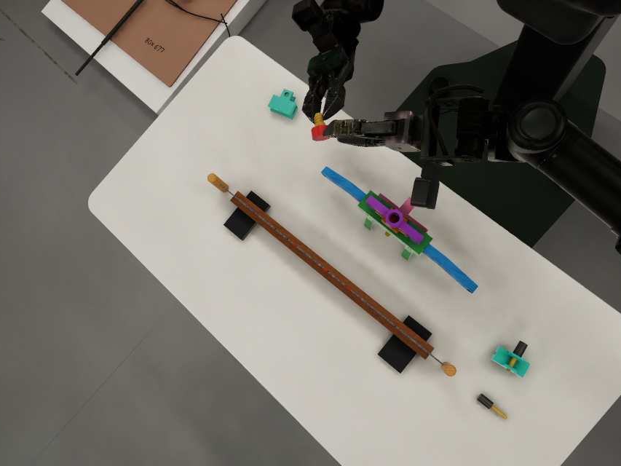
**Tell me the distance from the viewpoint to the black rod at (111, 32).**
2.13 meters.

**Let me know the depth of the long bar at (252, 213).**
1.12 meters.

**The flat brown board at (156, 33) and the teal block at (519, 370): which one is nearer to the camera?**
The teal block.

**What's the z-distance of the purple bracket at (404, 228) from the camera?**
0.95 meters.

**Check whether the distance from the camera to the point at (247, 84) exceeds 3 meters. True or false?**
False.

